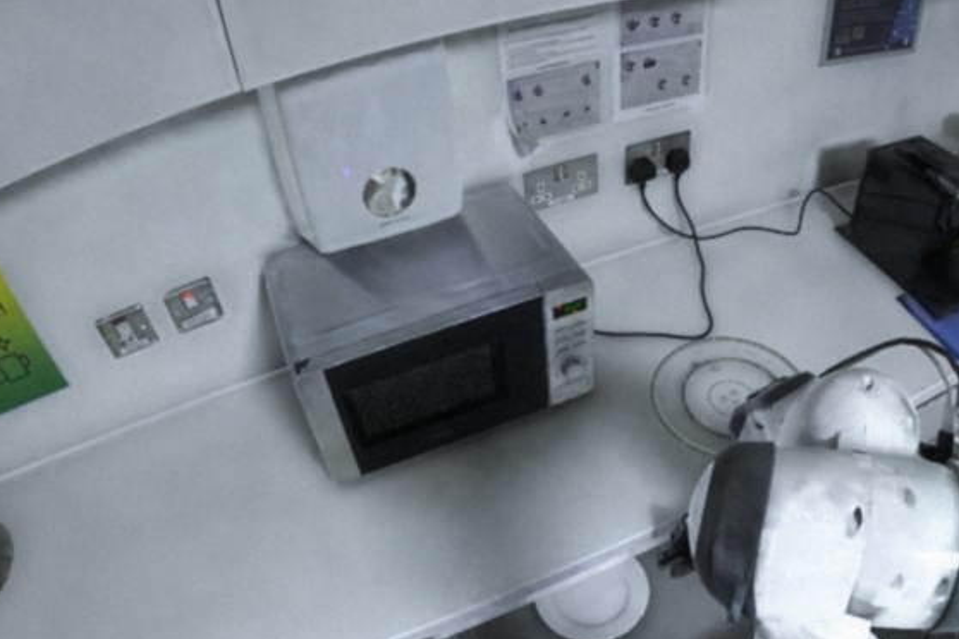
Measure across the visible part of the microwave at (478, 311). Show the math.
True size: about 43.3 cm
Opposite edges: (290, 374), (587, 275)
Apparent size = sqrt((587 - 290)^2 + (374 - 275)^2) = 313 px
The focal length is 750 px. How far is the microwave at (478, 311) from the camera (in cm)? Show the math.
Distance from the camera = focal length * true size / apparent size = 750 * 43.3 / 313 = 103.8 cm
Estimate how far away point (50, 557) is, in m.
1.06
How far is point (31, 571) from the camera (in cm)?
104.5
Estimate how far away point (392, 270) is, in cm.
109.2
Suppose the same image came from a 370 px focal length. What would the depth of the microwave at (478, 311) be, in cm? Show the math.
Distance from the camera = focal length * true size / apparent size = 370 * 43.3 / 313 = 51.2 cm
